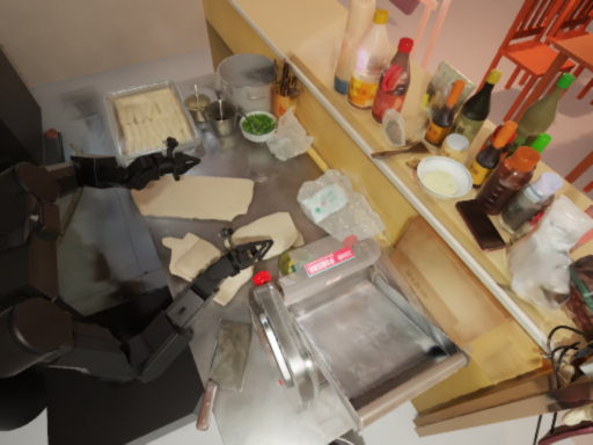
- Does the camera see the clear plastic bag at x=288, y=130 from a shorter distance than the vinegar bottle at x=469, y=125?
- no
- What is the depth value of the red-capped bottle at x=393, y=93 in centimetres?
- That's 117.1 cm.
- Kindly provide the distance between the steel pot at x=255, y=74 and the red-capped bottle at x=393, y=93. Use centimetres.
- ~86.9 cm
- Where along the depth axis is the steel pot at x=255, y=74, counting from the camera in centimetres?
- The depth is 177.0 cm.
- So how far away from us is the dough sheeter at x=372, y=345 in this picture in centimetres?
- Depth: 74.3 cm.
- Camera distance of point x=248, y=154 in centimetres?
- Looks like 157.3 cm.
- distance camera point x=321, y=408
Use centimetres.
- 99.9 cm or so.
